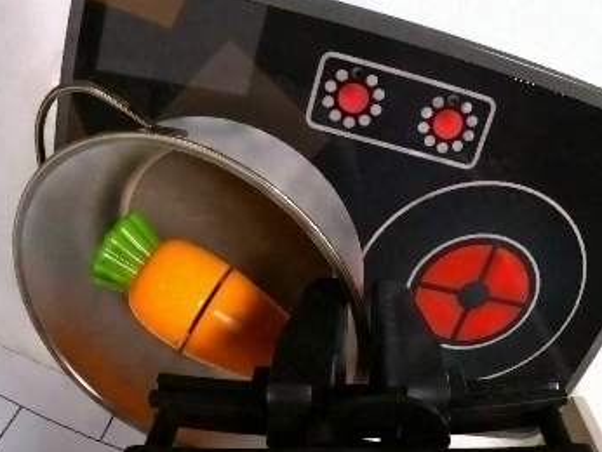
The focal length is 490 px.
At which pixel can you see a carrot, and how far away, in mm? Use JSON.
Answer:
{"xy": [239, 343], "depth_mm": 159}

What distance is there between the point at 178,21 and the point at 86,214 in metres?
0.082

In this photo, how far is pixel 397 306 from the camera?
12.7cm

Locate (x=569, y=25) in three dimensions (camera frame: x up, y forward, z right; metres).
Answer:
(0.074, 0.151, 0.101)

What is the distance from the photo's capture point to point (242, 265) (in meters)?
0.188

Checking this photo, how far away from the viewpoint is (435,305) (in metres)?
0.205

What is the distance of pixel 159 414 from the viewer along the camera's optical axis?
10.7 centimetres

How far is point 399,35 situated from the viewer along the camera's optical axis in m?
0.158

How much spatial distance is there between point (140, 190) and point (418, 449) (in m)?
0.142

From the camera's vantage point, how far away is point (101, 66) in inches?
6.89

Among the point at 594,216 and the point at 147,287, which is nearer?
the point at 147,287

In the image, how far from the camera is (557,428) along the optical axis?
0.092m

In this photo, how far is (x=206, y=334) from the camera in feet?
0.516

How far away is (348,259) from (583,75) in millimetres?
118

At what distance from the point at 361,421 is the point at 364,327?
3.5 centimetres

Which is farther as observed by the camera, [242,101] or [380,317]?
[242,101]

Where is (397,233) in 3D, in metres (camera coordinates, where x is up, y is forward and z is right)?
(-0.003, 0.192, 0.038)
